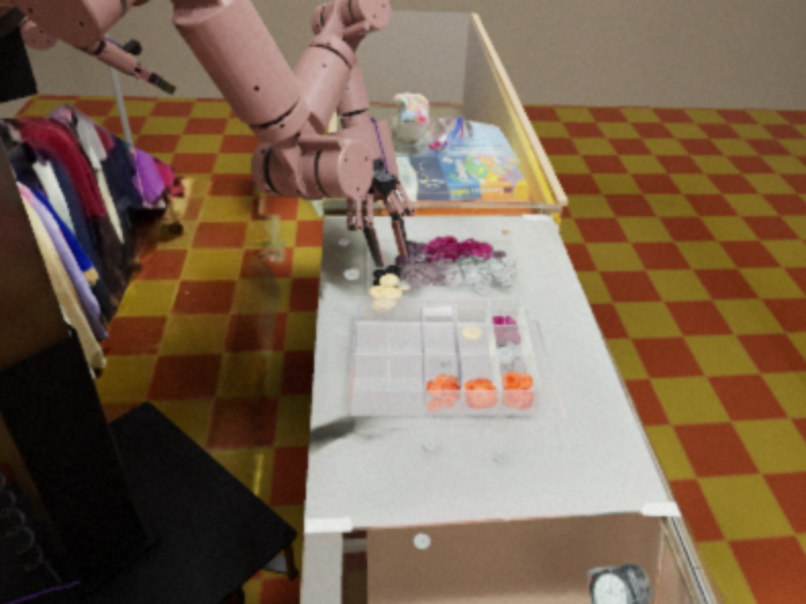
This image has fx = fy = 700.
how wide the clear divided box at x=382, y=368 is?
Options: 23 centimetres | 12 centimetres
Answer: 23 centimetres
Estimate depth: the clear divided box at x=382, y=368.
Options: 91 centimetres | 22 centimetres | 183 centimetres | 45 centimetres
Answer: 91 centimetres
